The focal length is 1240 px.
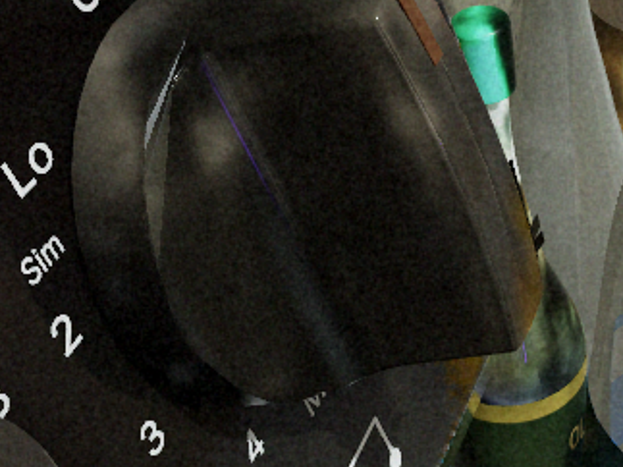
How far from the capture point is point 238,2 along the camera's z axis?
134 millimetres

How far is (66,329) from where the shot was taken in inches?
5.28

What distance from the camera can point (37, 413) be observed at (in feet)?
0.427

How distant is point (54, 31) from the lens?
0.135m

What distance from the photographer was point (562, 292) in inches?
12.54

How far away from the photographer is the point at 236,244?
139mm

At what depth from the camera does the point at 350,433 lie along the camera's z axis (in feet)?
0.585

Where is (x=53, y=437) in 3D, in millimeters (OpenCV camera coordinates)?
(-27, 21, 132)

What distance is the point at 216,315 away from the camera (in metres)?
0.138

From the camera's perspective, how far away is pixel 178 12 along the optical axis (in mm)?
138

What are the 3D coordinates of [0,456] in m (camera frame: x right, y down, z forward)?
(-0.027, 0.020, 0.112)
